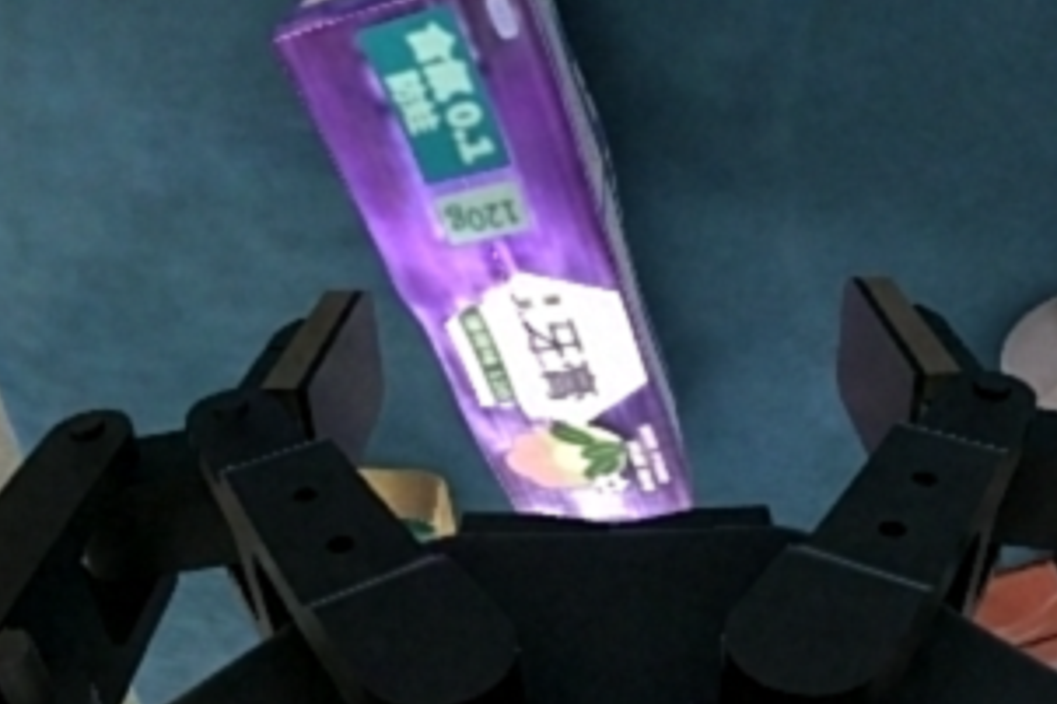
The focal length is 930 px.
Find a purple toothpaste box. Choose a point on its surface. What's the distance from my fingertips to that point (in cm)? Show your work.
Where the fingertips would meet: pixel (609, 328), depth ≈ 15.6 cm
Purple toothpaste box: pixel (533, 204), depth ≈ 21.0 cm
Ahead = object depth − fingertip depth = 21.0 − 15.6 = 5.4 cm
Right of the fingertips ≈ -1.7 cm
Down from the fingertips ≈ -2.5 cm
Distance = √(ahead² + right² + down²) = √(5.4² + (-1.7)² + (-2.5)²) = 6.2 cm
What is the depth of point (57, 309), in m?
0.285
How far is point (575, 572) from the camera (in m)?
0.081
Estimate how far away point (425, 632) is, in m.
0.062
